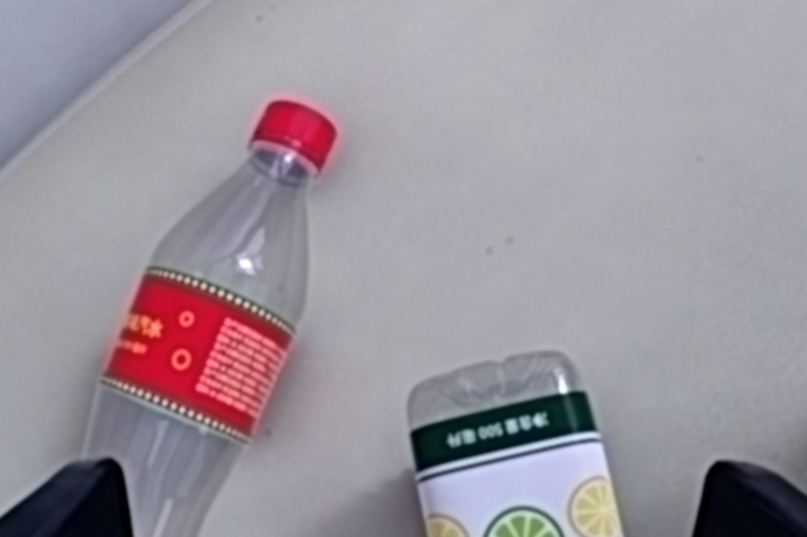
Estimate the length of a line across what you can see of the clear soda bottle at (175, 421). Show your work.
Real size ≈ 5.5 cm
Edges: (96, 390), (246, 449)
Size in the image = √((246 - 96)² + (449 - 390)²) = 161 px
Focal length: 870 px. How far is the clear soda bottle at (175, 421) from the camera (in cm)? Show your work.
Distance = focal length · real size / size in the image = 870 · 5.5 / 161 = 29.7 cm
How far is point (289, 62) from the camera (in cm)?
36.3
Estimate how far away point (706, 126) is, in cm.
32.5
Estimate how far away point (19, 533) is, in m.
0.088
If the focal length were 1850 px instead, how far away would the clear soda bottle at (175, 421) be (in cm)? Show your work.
Distance = focal length · real size / size in the image = 1850 · 5.5 / 161 = 63.2 cm
